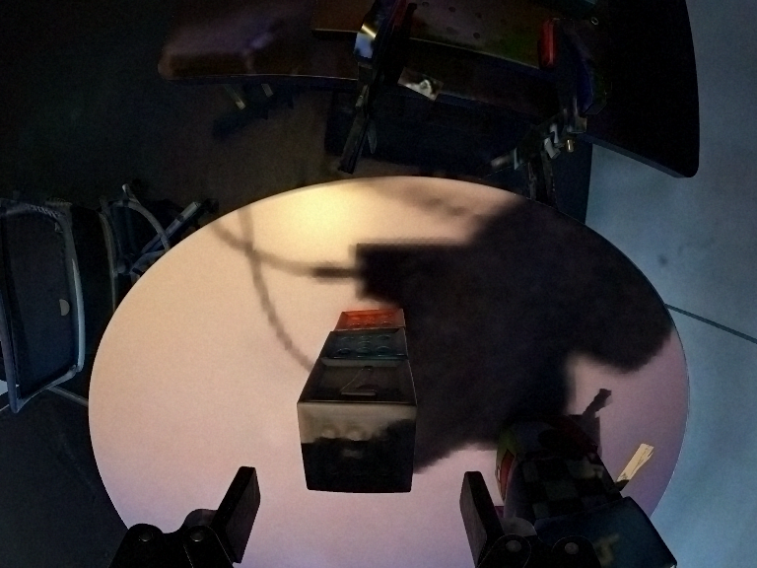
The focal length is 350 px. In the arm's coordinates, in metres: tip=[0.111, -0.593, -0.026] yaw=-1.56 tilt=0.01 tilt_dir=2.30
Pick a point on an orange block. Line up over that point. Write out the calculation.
Orange block: pixel (366, 321)
Spot straight below the gripper: (361, 452)
Gap right in the picture ≈ -0.003 m
Gap up in the picture ≈ 0.023 m
Picture right, in the arm's axes = (cos(yaw), sin(yaw)) = (cos(-1.56), sin(-1.56)) = (0.011, -1.000)
Picture up, in the arm's axes = (-sin(yaw), cos(yaw)) = (1.000, 0.011)
Move = gap right × picture right + gap up × picture up = -0.003 × (0.011, -1.000) + 0.023 × (1.000, 0.011) = (0.023, 0.003) m
New position = tip + move = (0.111, -0.593) + (0.023, 0.003) = (0.134, -0.590) m
Distance to move = √(0.023² + 0.003²) = 0.023 m
Lined up to begin with (within 0.02 m)? 0.023 ≥ 0.02, so no
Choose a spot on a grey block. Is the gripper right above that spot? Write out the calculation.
Grey block: pixel (353, 403)
Spot straight below the gripper: (361, 452)
Gap right in the picture ≈ -0.004 m
Gap up in the picture ≈ 0.027 m
Picture right, in the arm's axes = (cos(yaw), sin(yaw)) = (cos(-1.56), sin(-1.56)) = (0.011, -1.000)
Picture up, in the arm's axes = (-sin(yaw), cos(yaw)) = (1.000, 0.011)
Move = gap right × picture right + gap up × picture up = -0.004 × (0.011, -1.000) + 0.027 × (1.000, 0.011) = (0.027, 0.004) m
New position = tip + move = (0.111, -0.593) + (0.027, 0.004) = (0.138, -0.589) m
Distance to move = √(0.027² + 0.004²) = 0.027 m
Lined up (within 0.02 m)? 0.027 ≥ 0.02, so no
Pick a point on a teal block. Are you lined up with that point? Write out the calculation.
Teal block: pixel (369, 342)
Spot straight below the gripper: (361, 452)
Gap right in the picture ≈ 0.001 m
Gap up in the picture ≈ 0.025 m
Picture right, in the arm's axes = (cos(yaw), sin(yaw)) = (cos(-1.56), sin(-1.56)) = (0.011, -1.000)
Picture up, in the arm's axes = (-sin(yaw), cos(yaw)) = (1.000, 0.011)
Move = gap right × picture right + gap up × picture up = 0.001 × (0.011, -1.000) + 0.025 × (1.000, 0.011) = (0.025, -0.001) m
New position = tip + move = (0.111, -0.593) + (0.025, -0.001) = (0.136, -0.594) m
Distance to move = √(0.025² + (-0.001)²) = 0.025 m
Lined up (within 0.02 m)? 0.025 ≥ 0.02, so no
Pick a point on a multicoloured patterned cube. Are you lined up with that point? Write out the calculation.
Multicoloured patterned cube: pixel (557, 427)
Spot straight below the gripper: (361, 452)
Gap right in the picture ≈ 0.185 m
Gap up in the picture ≈ -0.090 m (as if seen from straight overhead; perspective puts the point's pixel above the landing spot)
Picture right, in the arm's axes = (cos(yaw), sin(yaw)) = (cos(-1.56), sin(-1.56)) = (0.011, -1.000)
Picture up, in the arm's axes = (-sin(yaw), cos(yaw)) = (1.000, 0.011)
Move = gap right × picture right + gap up × picture up = 0.185 × (0.011, -1.000) + (-0.090) × (1.000, 0.011) = (-0.088, -0.186) m
New position = tip + move = (0.111, -0.593) + (-0.088, -0.186) = (0.023, -0.779) m
Distance to move = √((-0.088)² + (-0.186)²) = 0.206 m
Lined up (within 0.02 m)? 0.206 ≥ 0.02, so no
